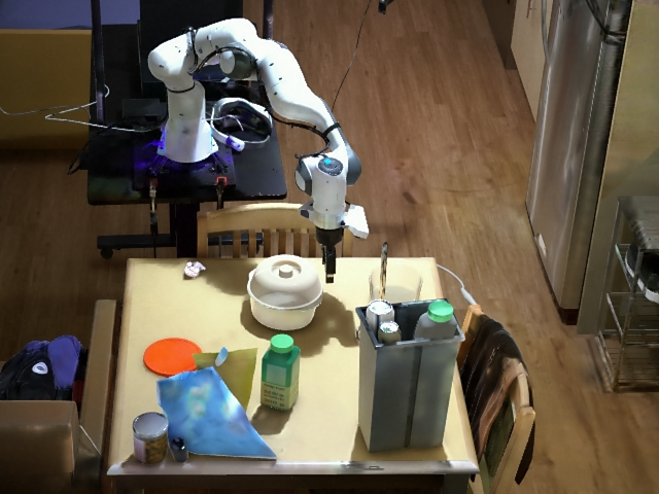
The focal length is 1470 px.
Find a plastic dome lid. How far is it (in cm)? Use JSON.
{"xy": [276, 282], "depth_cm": 397.0}
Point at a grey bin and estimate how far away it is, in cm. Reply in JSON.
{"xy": [391, 416], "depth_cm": 357.7}
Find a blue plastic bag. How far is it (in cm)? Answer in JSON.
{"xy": [222, 418], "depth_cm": 356.3}
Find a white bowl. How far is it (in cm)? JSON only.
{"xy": [261, 315], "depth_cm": 402.6}
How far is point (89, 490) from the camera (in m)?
3.66
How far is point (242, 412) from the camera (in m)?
3.57
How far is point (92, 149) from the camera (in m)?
4.60
